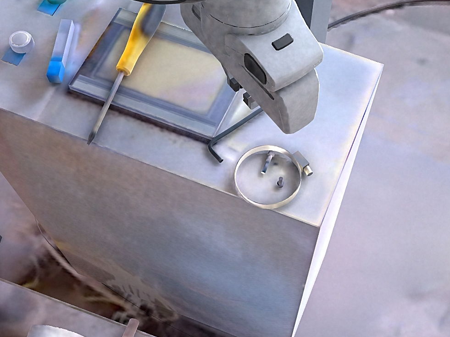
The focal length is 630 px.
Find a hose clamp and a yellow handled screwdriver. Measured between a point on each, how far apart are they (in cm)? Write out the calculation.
Hose clamp: at (295, 157), depth ~ 75.5 cm
Yellow handled screwdriver: at (148, 21), depth ~ 80.7 cm
Offset across the image ~ 25.9 cm
Depth offset = 80.7 - 75.5 = 5.2 cm
Total distance = sqrt(offset across the image**2 + depth offset**2) = sqrt(25.9**2 + 5.2**2) = 26.4 cm
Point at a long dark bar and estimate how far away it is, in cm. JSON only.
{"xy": [211, 150], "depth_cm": 76.1}
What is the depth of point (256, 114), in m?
0.789
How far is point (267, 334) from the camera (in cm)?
127.8
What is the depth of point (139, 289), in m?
1.353
